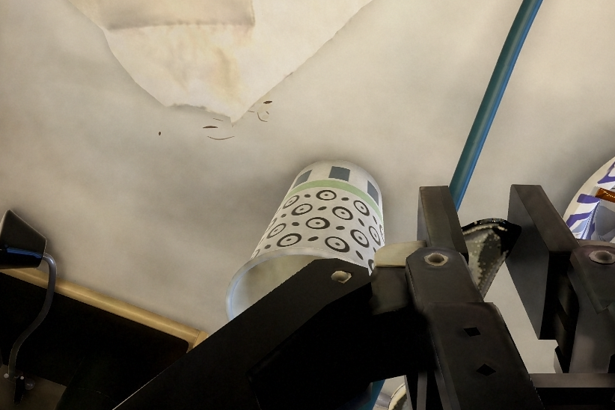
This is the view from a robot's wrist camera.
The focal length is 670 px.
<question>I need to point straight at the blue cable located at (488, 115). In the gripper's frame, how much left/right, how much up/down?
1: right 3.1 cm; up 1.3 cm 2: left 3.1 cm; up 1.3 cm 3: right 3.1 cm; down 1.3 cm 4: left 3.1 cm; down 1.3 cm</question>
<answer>3</answer>
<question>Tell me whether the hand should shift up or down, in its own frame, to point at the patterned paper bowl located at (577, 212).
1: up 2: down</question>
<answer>2</answer>
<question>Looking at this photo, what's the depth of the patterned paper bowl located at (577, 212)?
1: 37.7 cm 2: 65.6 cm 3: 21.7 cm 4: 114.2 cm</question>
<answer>1</answer>
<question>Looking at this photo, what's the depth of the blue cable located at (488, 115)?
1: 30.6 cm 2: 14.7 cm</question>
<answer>1</answer>
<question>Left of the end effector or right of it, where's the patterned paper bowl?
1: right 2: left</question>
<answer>1</answer>
